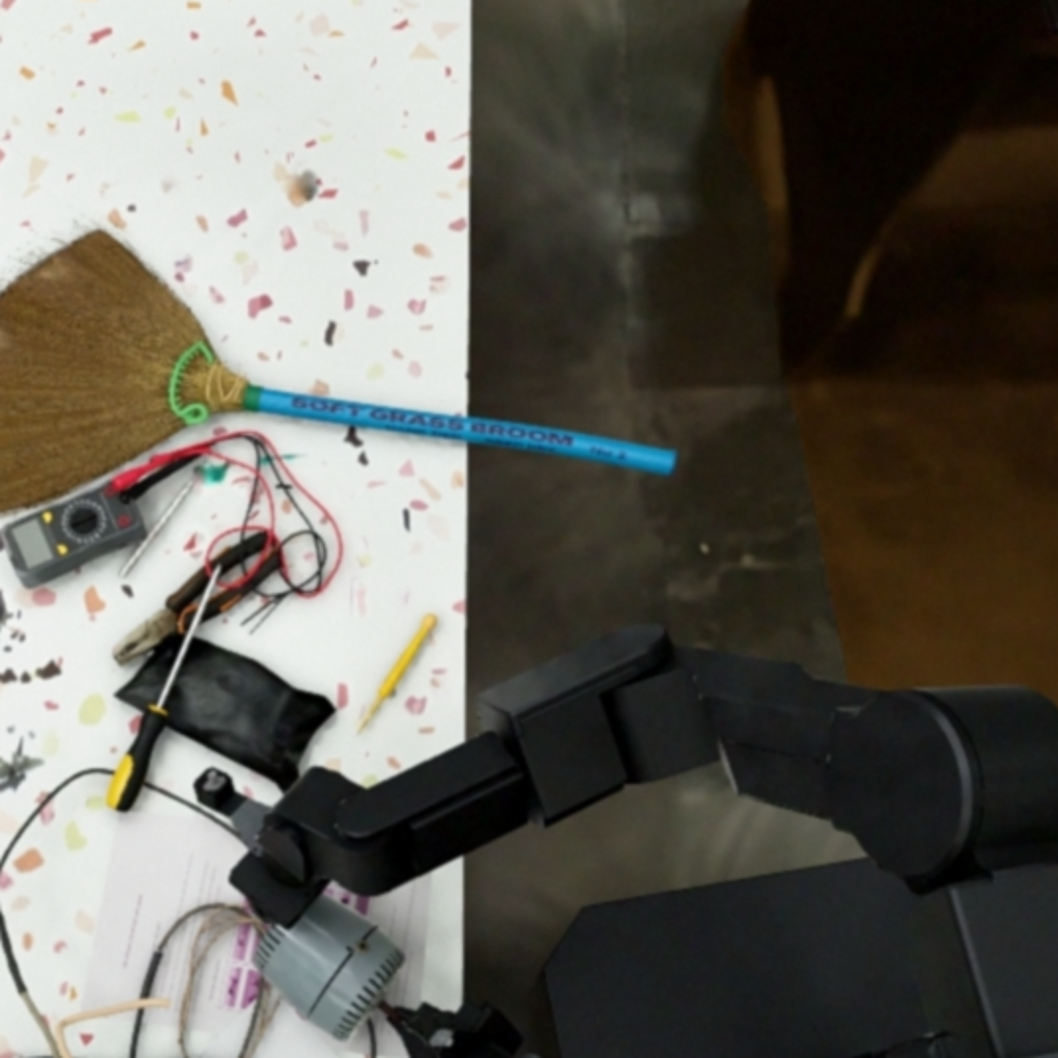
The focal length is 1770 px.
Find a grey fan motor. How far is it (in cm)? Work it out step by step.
Location: (328, 1013)
Opposite edges: (343, 1042), (399, 948)
Apparent size = √((399 - 343)² + (1042 - 948)²) = 109 px
Real size ≈ 9.2 cm
Distance from the camera = focal length × real size / apparent size = 1770 × 9.2 / 109 = 149.4 cm
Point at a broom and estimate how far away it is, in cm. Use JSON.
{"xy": [36, 416], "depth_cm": 181.3}
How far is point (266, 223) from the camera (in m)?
1.924
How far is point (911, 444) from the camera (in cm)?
262.4
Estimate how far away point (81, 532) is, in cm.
173.5
